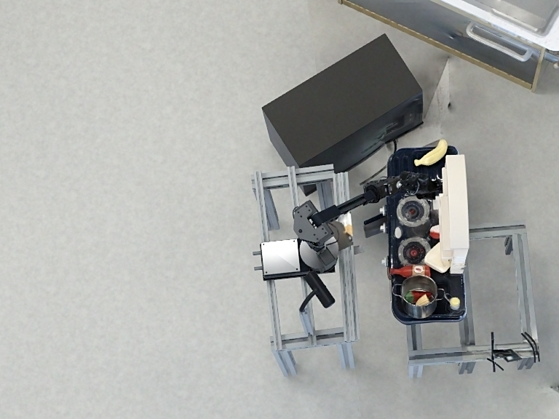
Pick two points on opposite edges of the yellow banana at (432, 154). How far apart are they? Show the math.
Actual span ≈ 8.6 cm
Edges: (421, 164), (447, 144)
Span in the image = √((447 − 421)² + (164 − 144)²) = 33 px
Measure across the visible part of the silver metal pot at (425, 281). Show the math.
Actual span ≈ 11.0 cm
Edges: (404, 280), (434, 310)
Span in the image = √((434 − 404)² + (310 − 280)²) = 42 px
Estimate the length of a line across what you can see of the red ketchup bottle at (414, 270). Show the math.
Actual span ≈ 10.2 cm
Edges: (390, 271), (430, 270)
Span in the image = √((430 − 390)² + (271 − 270)²) = 40 px
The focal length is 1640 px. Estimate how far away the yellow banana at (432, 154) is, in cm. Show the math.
Distance = focal length × actual span / span in the image = 1640 × 8.6 / 33 = 427.4 cm
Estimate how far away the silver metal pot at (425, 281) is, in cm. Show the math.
Distance = focal length × actual span / span in the image = 1640 × 11.0 / 42 = 429.5 cm
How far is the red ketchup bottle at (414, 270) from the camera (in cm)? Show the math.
Distance = focal length × actual span / span in the image = 1640 × 10.2 / 40 = 418.2 cm
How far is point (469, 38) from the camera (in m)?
4.708
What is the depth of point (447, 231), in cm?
397.9
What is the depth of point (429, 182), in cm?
407.3
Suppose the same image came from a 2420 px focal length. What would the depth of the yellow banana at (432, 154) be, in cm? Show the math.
Distance = focal length × actual span / span in the image = 2420 × 8.6 / 33 = 630.7 cm
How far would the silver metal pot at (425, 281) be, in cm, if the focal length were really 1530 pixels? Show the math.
Distance = focal length × actual span / span in the image = 1530 × 11.0 / 42 = 400.7 cm
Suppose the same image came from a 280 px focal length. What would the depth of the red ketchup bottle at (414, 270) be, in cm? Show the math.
Distance = focal length × actual span / span in the image = 280 × 10.2 / 40 = 71.4 cm
